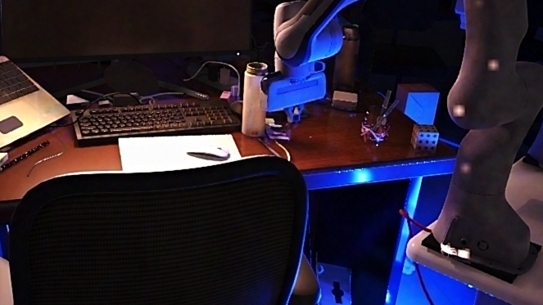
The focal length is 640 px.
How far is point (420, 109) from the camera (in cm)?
216.1
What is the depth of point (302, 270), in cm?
136.0
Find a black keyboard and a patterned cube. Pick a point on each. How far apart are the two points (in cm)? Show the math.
Black keyboard: pixel (169, 115), depth ≈ 179.6 cm
Patterned cube: pixel (425, 140), depth ≈ 176.8 cm
Gap in the image plane ≈ 71.3 cm
Depth gap = 179.6 - 176.8 = 2.8 cm
Total distance = √(gap in the image plane² + depth gap²) = √(71.3² + 2.8²) = 71.4 cm
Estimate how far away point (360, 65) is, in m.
2.58
